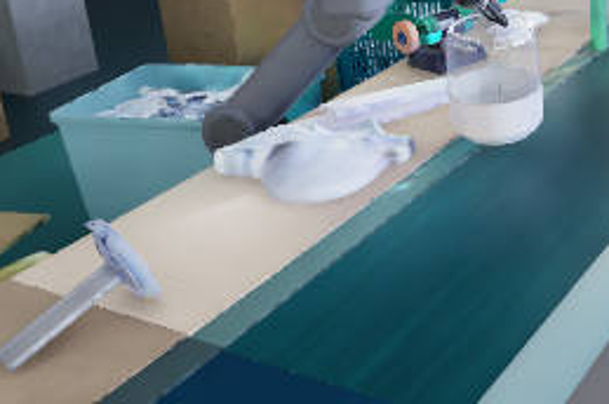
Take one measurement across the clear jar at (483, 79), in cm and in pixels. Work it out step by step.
Actual size: about 16.1 cm
Endpoints: (447, 83), (540, 74)
Apparent size = sqrt((540 - 447)^2 + (83 - 74)^2) = 93 px
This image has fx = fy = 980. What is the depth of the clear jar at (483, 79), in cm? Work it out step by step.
Distance from the camera = focal length * actual size / apparent size = 980 * 16.1 / 93 = 169.7 cm
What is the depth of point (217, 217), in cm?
159.3
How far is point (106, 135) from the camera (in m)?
3.114
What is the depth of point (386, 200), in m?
1.594
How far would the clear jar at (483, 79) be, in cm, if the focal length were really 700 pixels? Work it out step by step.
Distance from the camera = focal length * actual size / apparent size = 700 * 16.1 / 93 = 121.2 cm
